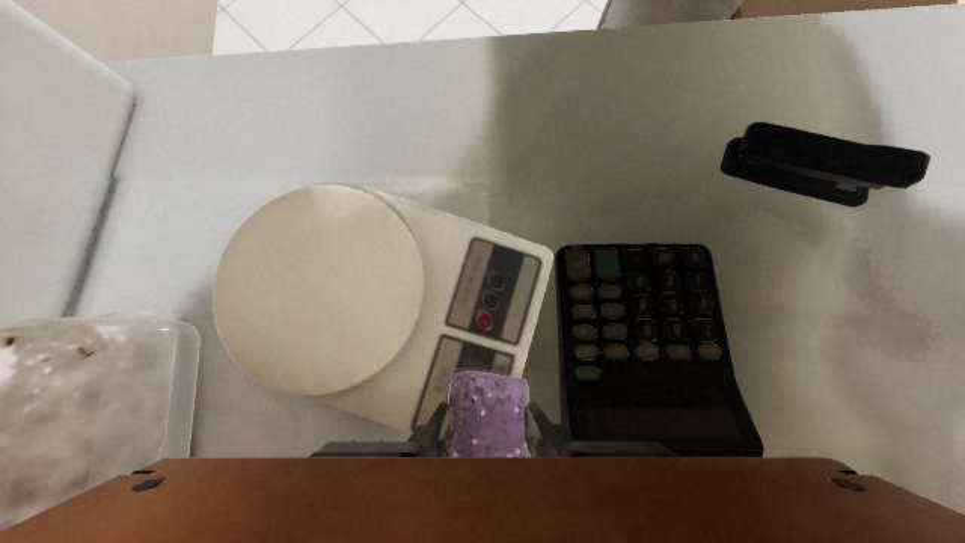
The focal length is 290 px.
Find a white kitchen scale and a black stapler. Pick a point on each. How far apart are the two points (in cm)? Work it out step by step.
White kitchen scale: pixel (364, 346), depth ≈ 18.9 cm
Black stapler: pixel (876, 168), depth ≈ 19.8 cm
Gap in the image plane ≈ 36.7 cm
Depth gap = 19.8 − 18.9 = 0.9 cm
Straight-line distance = √(gap in the image plane² + depth gap²) = √(36.7² + 0.9²) = 36.7 cm
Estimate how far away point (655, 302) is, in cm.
21.2
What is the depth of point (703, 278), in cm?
21.3
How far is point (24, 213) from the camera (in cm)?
20.9
